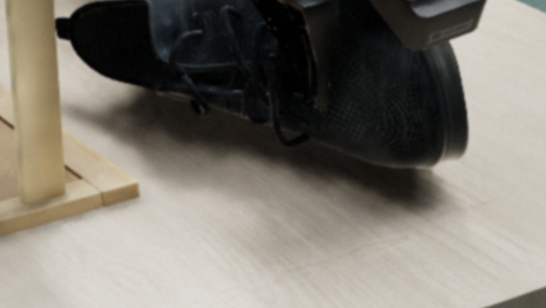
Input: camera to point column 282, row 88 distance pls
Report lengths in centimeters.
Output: Looking through the camera, point column 282, row 88 is about 108.5 cm away.
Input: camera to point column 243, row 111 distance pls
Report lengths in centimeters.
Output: Looking through the camera, point column 243, row 111 is about 107.8 cm away.
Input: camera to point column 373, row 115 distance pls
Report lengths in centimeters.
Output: Looking through the camera, point column 373, row 115 is about 100.9 cm away.
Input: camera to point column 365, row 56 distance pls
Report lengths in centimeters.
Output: Looking through the camera, point column 365, row 56 is about 101.4 cm away.
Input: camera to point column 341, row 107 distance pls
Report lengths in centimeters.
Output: Looking through the camera, point column 341, row 107 is about 103.2 cm away.
